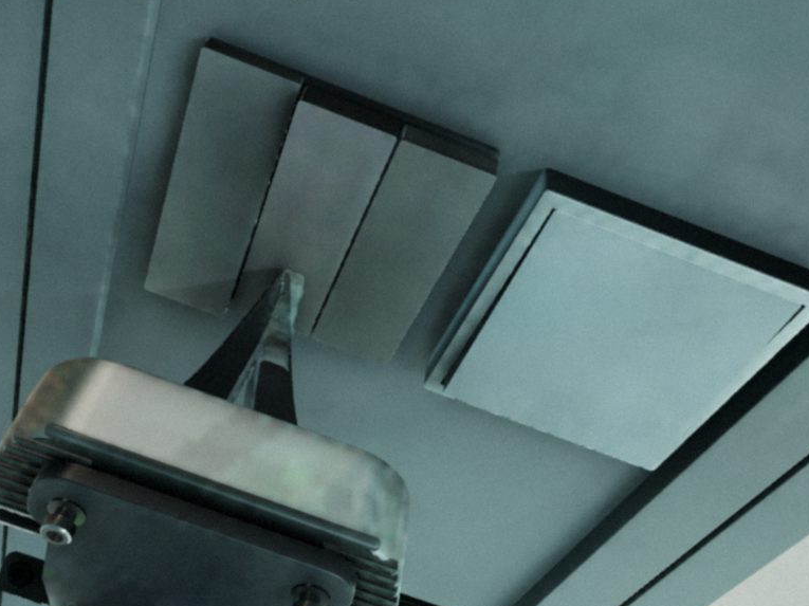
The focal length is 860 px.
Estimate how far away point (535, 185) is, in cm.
24.0
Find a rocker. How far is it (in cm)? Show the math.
Location: (206, 216)
Edges: (173, 162), (266, 193)
Size in pixels = sqrt((266 - 173)^2 + (193 - 162)^2) = 98 px
Actual size ≈ 2.8 cm
Distance from the camera = focal length * actual size / size in pixels = 860 * 2.8 / 98 = 24.6 cm
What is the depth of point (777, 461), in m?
0.283
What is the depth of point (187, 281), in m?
0.276
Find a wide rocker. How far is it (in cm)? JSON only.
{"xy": [614, 307], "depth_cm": 25.0}
